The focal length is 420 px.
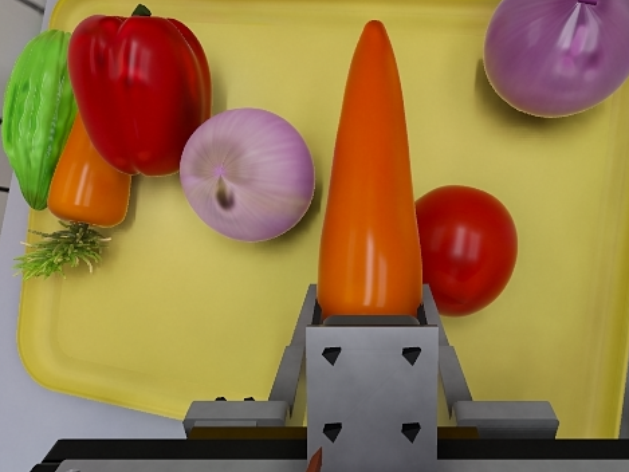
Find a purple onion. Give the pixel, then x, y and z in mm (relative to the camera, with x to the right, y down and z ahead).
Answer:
(234,165), at (-43, -39, 242)

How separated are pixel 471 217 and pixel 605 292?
0.110m

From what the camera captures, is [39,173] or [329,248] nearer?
[329,248]

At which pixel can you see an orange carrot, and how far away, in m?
[376, 211], 0.170 m

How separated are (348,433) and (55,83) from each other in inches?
12.77

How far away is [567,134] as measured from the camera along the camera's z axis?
247mm

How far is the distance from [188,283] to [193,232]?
37mm

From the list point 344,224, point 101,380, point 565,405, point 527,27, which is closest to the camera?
point 344,224

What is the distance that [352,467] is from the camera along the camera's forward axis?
8.7 centimetres

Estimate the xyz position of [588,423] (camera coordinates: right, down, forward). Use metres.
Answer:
(0.163, 0.111, 0.230)

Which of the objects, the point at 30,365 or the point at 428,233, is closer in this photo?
the point at 428,233

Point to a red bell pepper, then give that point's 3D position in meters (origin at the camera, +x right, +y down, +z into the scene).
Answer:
[137,130], at (-0.101, -0.061, 0.263)

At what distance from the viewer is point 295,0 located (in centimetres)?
30.0

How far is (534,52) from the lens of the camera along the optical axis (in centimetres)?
20.4

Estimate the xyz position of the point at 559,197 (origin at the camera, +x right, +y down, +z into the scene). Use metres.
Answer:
(0.152, -0.024, 0.246)

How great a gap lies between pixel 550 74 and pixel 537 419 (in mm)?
175

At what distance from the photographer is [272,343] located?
0.298m

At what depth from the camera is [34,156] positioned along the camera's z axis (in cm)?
31.0

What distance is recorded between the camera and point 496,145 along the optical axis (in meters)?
0.260

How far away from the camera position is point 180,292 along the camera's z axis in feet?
1.058
